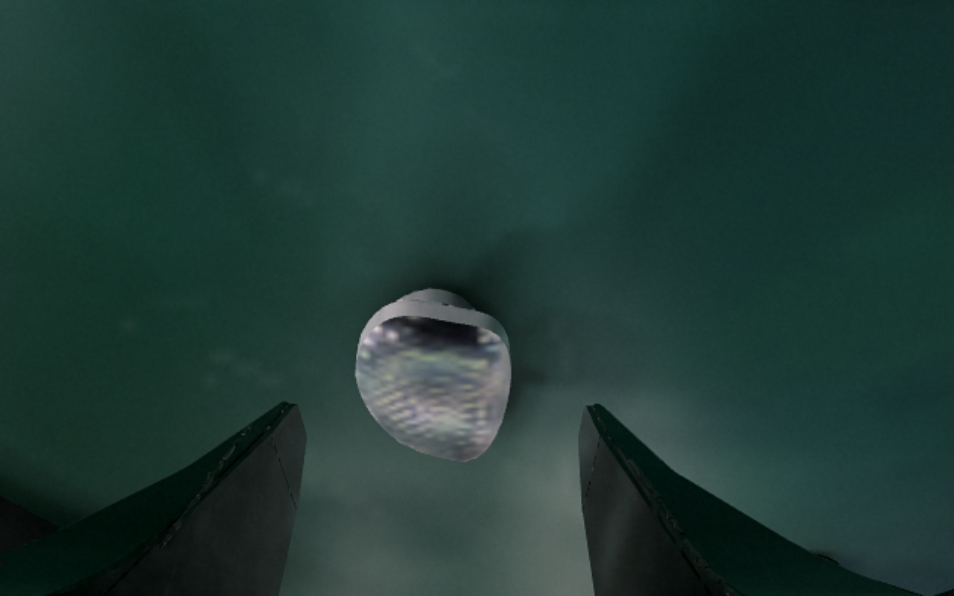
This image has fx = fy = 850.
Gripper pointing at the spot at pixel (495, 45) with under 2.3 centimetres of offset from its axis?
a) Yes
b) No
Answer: b
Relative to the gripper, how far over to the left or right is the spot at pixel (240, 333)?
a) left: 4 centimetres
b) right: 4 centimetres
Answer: a
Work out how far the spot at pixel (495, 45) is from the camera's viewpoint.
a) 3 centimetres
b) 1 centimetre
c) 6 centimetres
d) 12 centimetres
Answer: d
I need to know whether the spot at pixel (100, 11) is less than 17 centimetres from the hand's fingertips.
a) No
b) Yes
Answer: b
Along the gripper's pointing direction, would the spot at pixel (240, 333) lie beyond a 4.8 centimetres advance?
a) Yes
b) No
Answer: b
